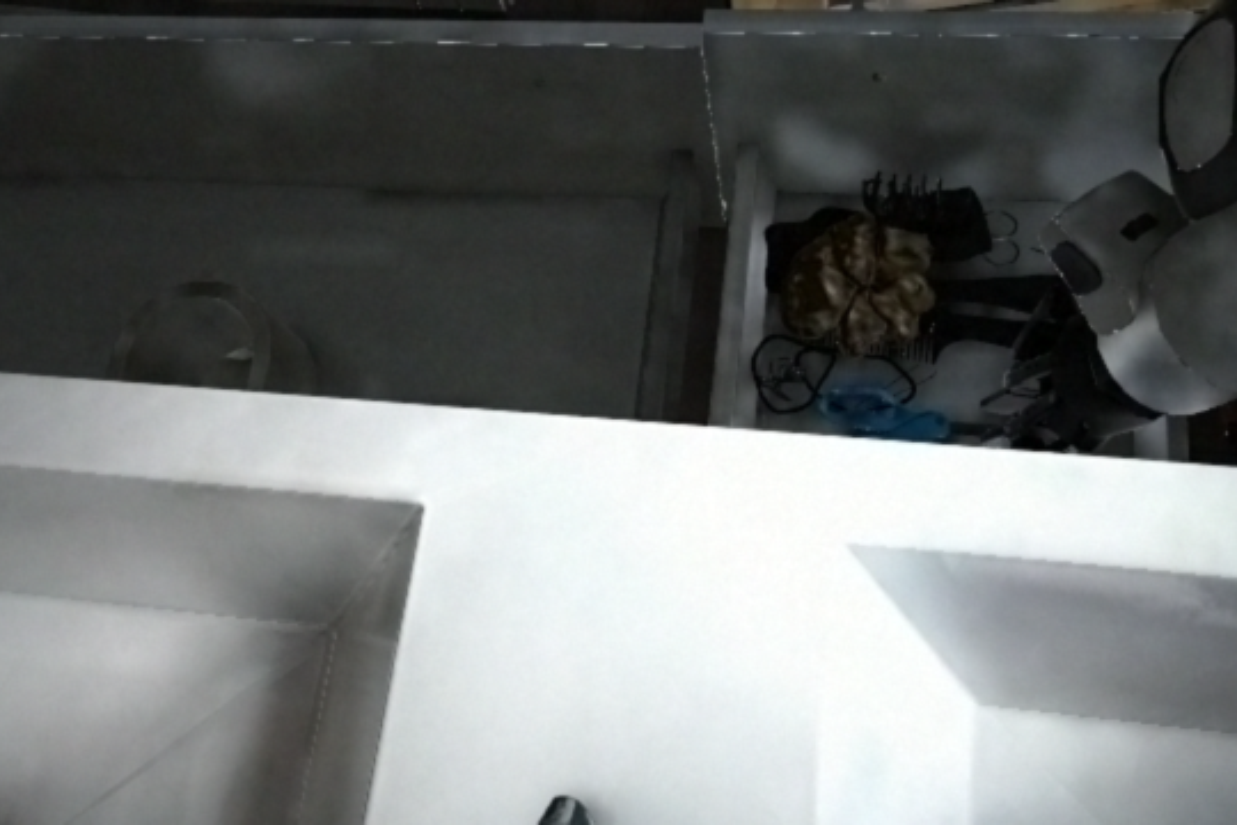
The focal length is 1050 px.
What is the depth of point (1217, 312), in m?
0.473
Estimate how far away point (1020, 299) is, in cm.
77.1
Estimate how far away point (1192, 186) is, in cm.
47.4
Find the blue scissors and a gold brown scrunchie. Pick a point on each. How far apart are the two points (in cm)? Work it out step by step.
Blue scissors: pixel (924, 429), depth ≈ 74.8 cm
Gold brown scrunchie: pixel (828, 294), depth ≈ 73.9 cm
Offset in the image plane ≈ 11.8 cm
Depth offset = 74.8 − 73.9 = 0.9 cm
Total distance = √(offset in the image plane² + depth offset²) = √(11.8² + 0.9²) = 11.8 cm
